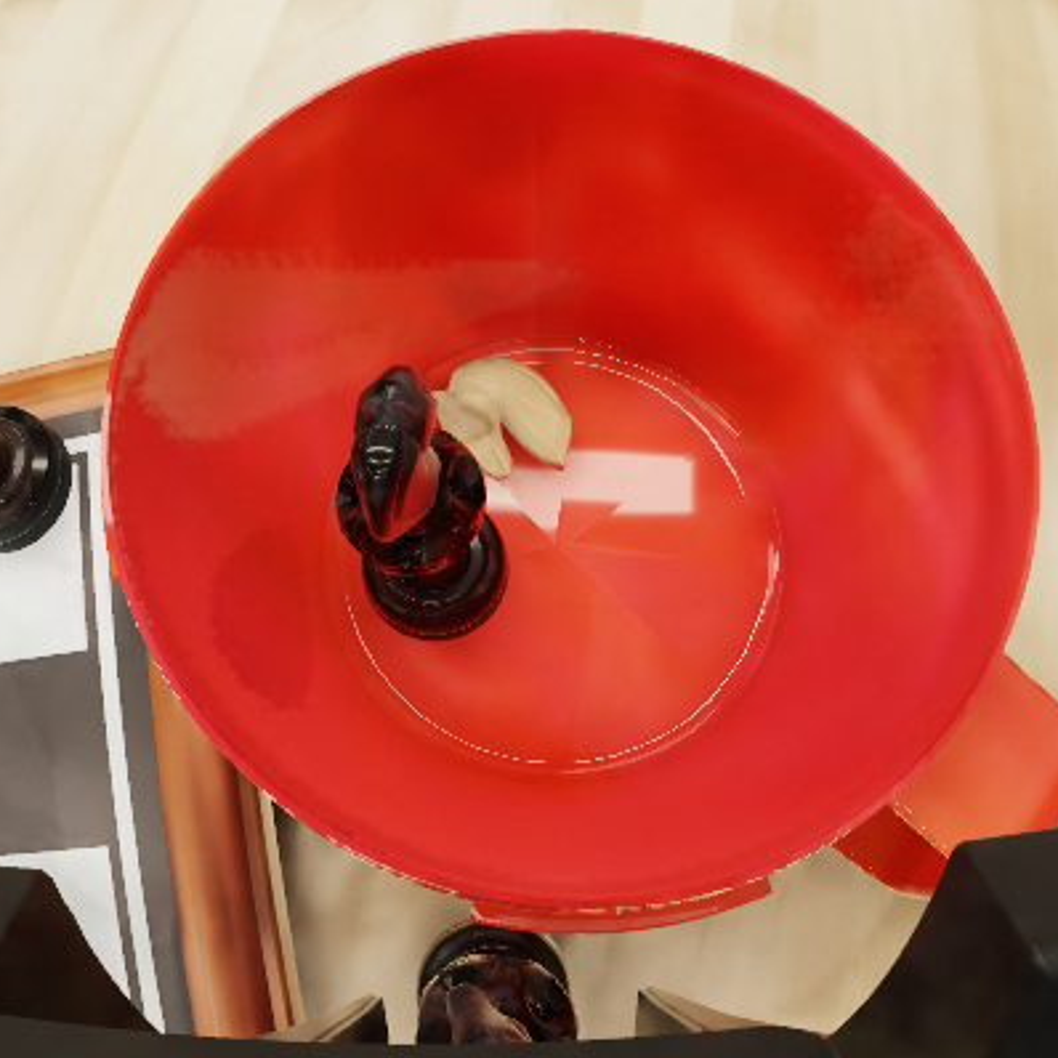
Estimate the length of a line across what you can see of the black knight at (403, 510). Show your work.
Real size ≈ 2.4 cm
Edge pixels: (342, 535), (483, 478)
Apparent size = sqrt((483 - 342)^2 + (535 - 478)^2) = 152 px
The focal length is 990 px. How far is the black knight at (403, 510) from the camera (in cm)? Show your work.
Distance from the camera = focal length * real size / apparent size = 990 * 2.4 / 152 = 15.6 cm
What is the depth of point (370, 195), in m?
0.176
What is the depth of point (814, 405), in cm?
19.1
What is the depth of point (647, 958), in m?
0.186
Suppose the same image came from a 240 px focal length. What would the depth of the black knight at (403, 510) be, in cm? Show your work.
Distance from the camera = focal length * real size / apparent size = 240 * 2.4 / 152 = 3.8 cm
